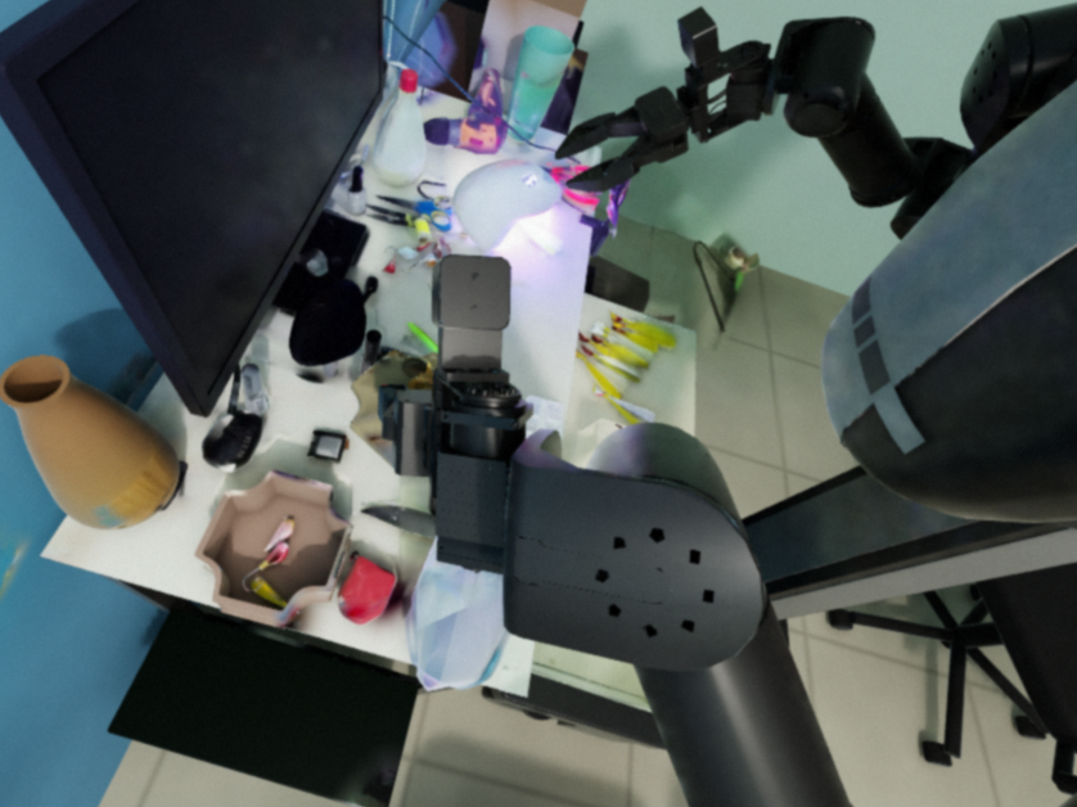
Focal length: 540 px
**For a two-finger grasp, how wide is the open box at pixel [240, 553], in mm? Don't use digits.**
one hundred thirty-four millimetres

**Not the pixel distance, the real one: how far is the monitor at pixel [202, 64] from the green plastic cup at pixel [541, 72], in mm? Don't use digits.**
six hundred sixty-six millimetres

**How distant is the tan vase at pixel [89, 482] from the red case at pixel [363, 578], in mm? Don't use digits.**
two hundred sixty-five millimetres

